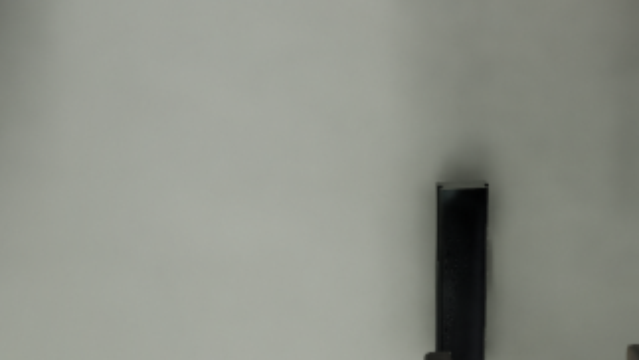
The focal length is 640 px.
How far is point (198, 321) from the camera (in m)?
0.25
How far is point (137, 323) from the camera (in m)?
0.25
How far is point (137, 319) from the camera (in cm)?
24.9
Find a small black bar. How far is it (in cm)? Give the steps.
Pixel: (465, 236)
Opposite edges: (435, 275), (486, 275)
Apparent size = 486 - 435 = 51 px
Physical size ≈ 1.8 cm
Distance = focal length * physical size / apparent size = 640 * 1.8 / 51 = 22.6 cm
